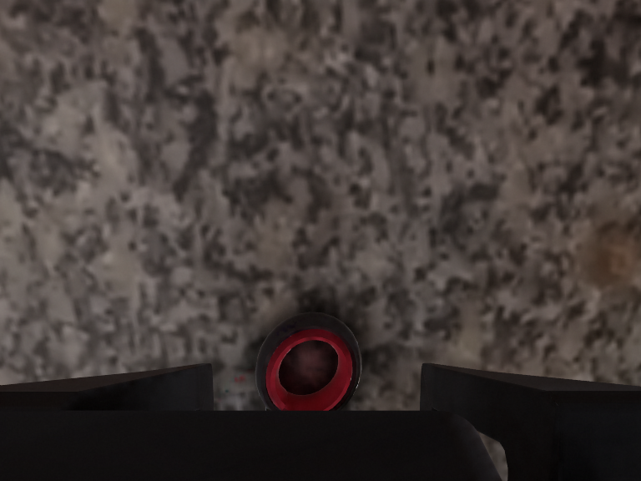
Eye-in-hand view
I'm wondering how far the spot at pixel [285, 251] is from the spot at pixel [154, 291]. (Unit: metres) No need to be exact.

Estimated: 0.04 metres.

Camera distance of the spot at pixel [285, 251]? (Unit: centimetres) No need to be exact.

I'd estimate 17 centimetres.

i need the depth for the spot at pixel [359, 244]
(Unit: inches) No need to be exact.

I'd say 7 inches.

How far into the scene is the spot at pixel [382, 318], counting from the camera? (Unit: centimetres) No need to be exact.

The camera is 17 centimetres from the spot at pixel [382, 318].

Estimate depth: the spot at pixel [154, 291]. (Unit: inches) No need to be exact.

The camera is 7 inches from the spot at pixel [154, 291].

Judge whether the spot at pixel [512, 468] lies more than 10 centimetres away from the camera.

No.

